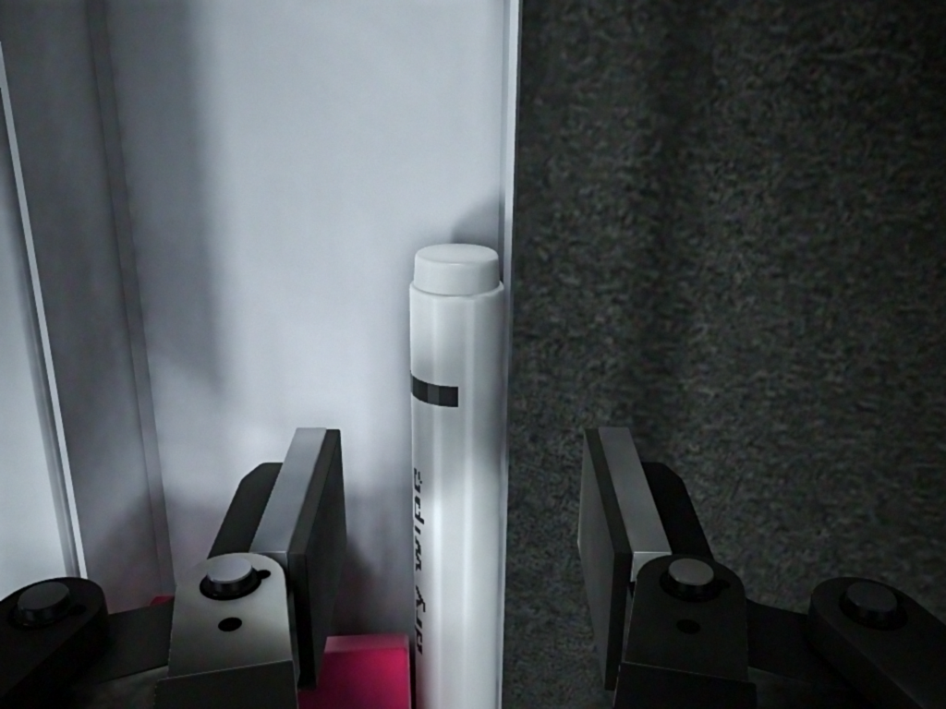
hand lateral shift for the surface at column 379, row 408 ... 1.5 centimeters to the left
the surface at column 322, row 76 distance from viewpoint ... 14.7 centimeters
side shift to align with the surface at column 383, row 398 ... 1.4 centimeters to the left
fingertip approach distance the surface at column 379, row 408 ... 1.5 centimeters
